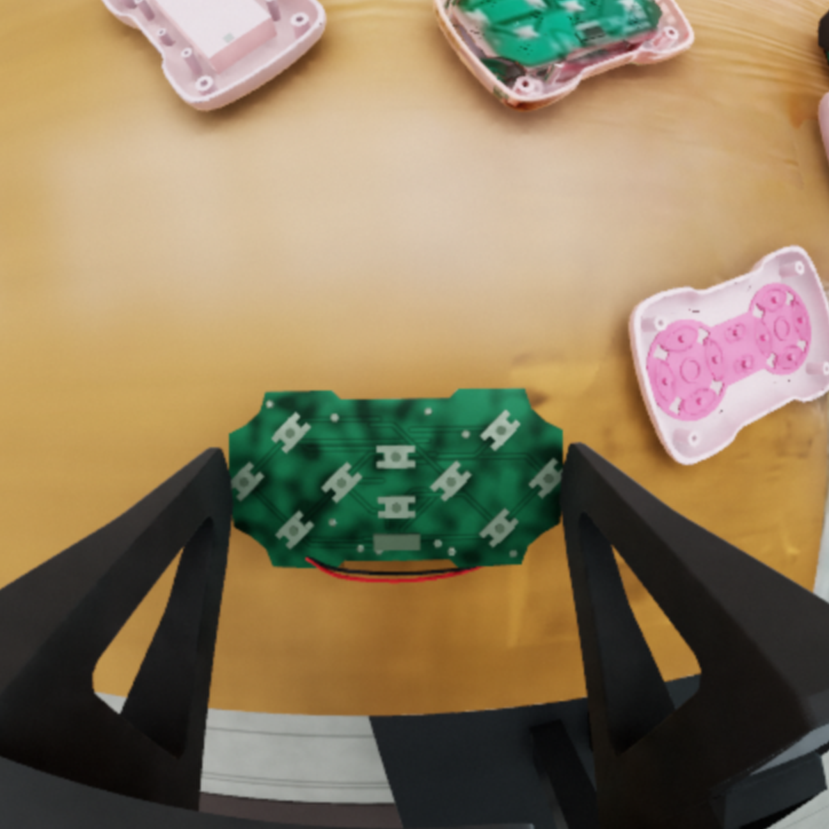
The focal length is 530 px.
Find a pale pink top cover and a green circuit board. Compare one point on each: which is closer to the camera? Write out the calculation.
Pale pink top cover: pixel (739, 350), depth: about 15.0 cm
Green circuit board: pixel (361, 478), depth: about 11.3 cm
Depths: 11.3 < 15.0
Closer: green circuit board
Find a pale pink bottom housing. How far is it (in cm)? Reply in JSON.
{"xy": [201, 39], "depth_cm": 13.6}
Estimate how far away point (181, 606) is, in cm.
9.2
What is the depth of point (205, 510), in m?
0.096
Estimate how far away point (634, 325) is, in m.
0.142
